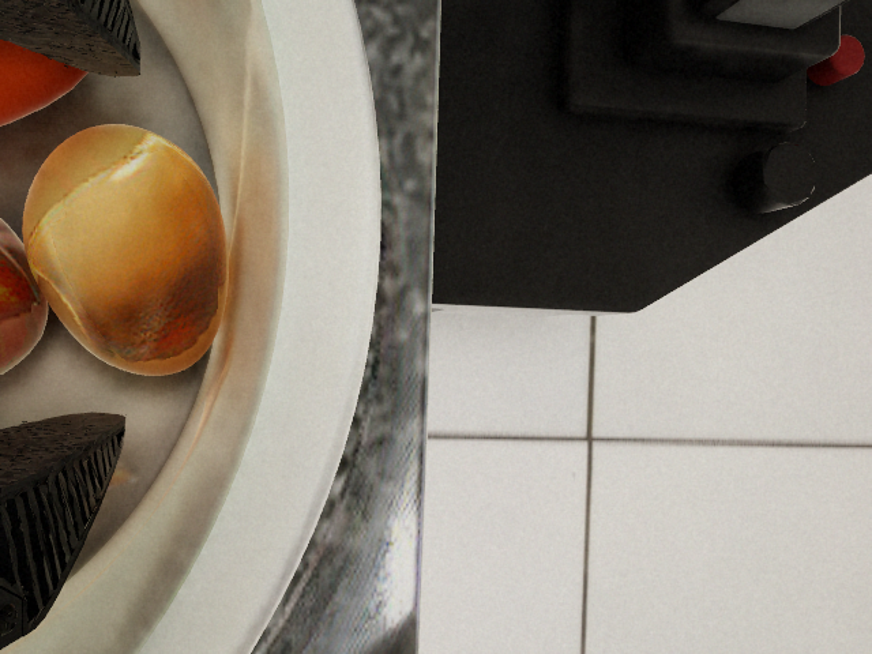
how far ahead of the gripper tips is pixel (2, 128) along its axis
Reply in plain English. Pixel (2, 128): 0.7 cm.
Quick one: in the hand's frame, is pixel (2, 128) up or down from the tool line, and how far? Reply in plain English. Roughly 2.9 cm up.
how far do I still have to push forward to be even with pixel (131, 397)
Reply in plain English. About 1.3 cm along the axis.
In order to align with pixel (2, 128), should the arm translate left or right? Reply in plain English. Easy: left.
